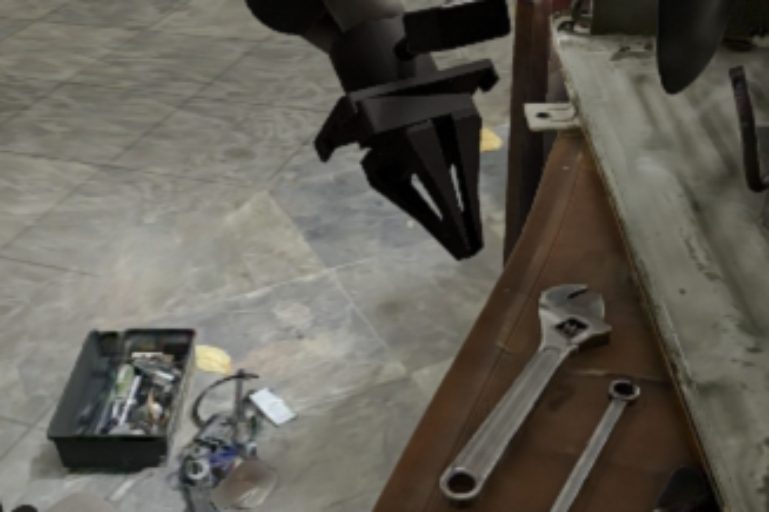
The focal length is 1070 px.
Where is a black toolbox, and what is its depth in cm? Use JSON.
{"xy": [81, 402], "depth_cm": 195.1}
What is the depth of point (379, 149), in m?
0.622
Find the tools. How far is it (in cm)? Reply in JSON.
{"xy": [161, 372], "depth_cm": 198.0}
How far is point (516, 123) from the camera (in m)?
1.443
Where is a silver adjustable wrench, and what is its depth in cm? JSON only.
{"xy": [570, 327], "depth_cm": 60.5}
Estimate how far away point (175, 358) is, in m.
2.045
